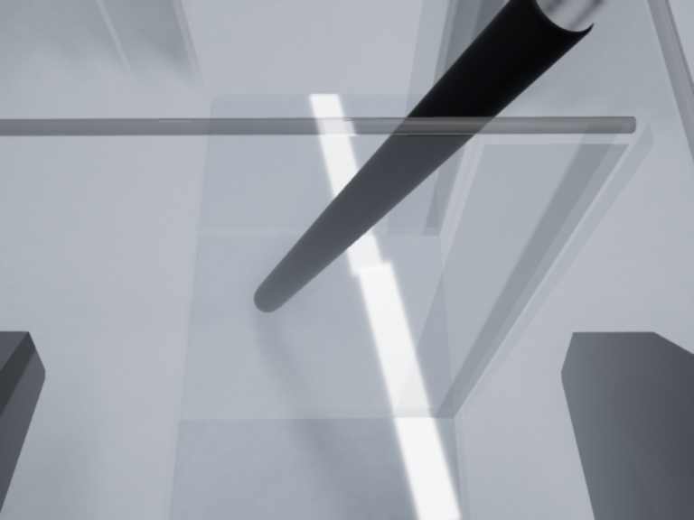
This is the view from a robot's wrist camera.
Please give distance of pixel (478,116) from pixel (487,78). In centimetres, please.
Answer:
0.6 centimetres
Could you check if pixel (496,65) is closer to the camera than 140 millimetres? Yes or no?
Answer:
Yes
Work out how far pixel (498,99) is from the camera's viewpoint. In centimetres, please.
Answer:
6.8 centimetres
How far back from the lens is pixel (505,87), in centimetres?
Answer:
6.6 centimetres
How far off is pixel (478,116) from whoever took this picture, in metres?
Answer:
0.071 metres
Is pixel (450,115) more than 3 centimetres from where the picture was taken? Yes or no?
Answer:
Yes
